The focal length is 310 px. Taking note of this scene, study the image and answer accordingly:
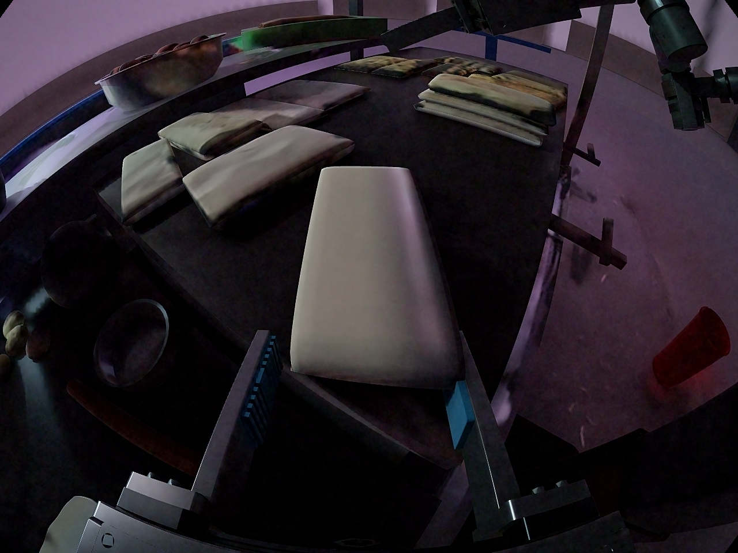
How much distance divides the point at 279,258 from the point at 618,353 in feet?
5.717

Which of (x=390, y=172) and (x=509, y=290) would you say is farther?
(x=390, y=172)

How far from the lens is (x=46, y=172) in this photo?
253 millimetres

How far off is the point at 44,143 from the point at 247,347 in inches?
27.86

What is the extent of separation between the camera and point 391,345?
4.39 inches

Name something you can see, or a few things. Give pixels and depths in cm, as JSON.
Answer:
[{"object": "small bowl", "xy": [136, 361], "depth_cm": 26.9}, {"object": "packet", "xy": [366, 220], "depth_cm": 17.1}, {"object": "green rectangular tray", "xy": [270, 34], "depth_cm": 57.0}]

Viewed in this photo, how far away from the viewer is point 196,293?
0.627ft

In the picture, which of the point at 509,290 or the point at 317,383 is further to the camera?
the point at 509,290

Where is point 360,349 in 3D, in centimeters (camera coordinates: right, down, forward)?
(-0.3, 2.7, 11.1)

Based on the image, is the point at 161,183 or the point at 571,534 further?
the point at 161,183

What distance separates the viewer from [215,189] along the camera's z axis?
0.218 meters

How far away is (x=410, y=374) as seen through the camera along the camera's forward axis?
0.109 metres

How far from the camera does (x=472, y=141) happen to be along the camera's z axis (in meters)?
0.312

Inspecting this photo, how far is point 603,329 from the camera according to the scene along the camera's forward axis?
1.312 metres

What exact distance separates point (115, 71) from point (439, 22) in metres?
0.511

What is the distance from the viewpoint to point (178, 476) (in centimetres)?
21.5

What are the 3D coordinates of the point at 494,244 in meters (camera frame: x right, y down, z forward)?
(0.088, -0.022, 0.203)

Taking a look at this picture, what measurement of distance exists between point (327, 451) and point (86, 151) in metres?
0.479
